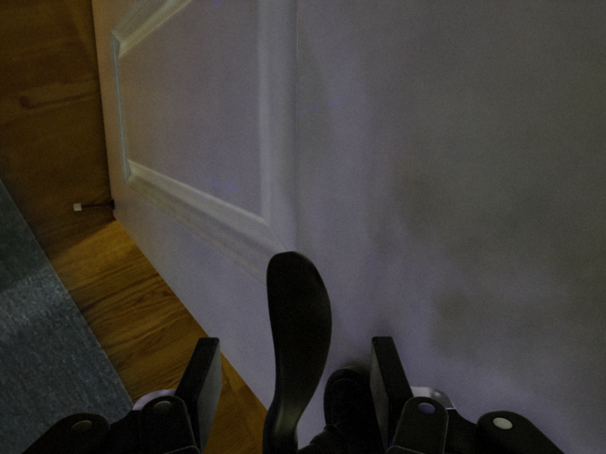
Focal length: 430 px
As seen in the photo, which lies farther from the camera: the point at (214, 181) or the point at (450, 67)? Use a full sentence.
Of the point at (214, 181) and the point at (450, 67), the more remote from the camera is the point at (214, 181).

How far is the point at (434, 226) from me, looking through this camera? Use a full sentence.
The camera depth at the point at (434, 226) is 15.8 cm.

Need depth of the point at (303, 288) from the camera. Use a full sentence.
The distance between the camera and the point at (303, 288) comes out to 15.1 cm.

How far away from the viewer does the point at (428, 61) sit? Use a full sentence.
The point at (428, 61) lies at roughly 15.2 cm from the camera.

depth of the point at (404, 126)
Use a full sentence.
Measured from the camera, the point at (404, 126) is 16.5 cm away.

